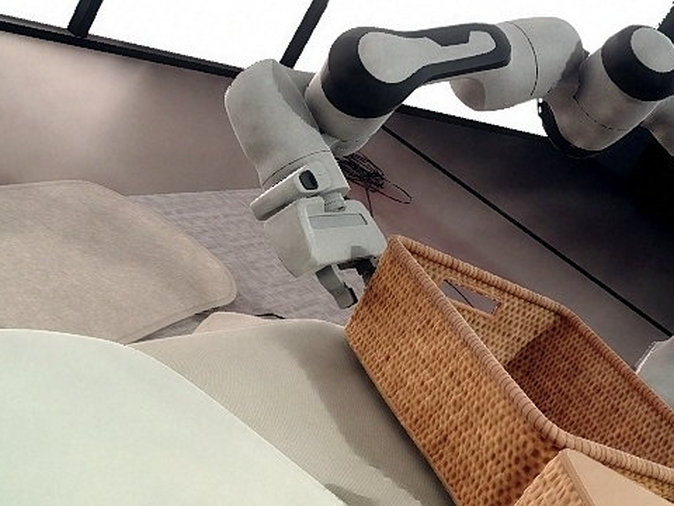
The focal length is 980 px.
Next, the distance between the beige-grey flat rounded rectangle at (9, 257) and the point at (61, 397).
Answer:
1.2 metres
Does the beige-grey flat rounded rectangle at (9, 257) lie beyond 3.6 metres of the camera? Return a boolean.
Answer:
false
Looking at this photo, is the point at (167, 169) or the point at (61, 397) farther from where the picture was taken?
Answer:
the point at (167, 169)
how far away is the point at (433, 49) from the camera in this shot
Answer:
1.1 metres
Is it the point at (598, 68) or the point at (87, 262) that's farther from the camera?
Answer:
the point at (87, 262)
Tell me how far into the scene the point at (369, 353) sits, measured from the camera.
Answer:
1.0 metres
Tell me the distance from the camera to the point at (257, 232).
Answer:
2.6 metres
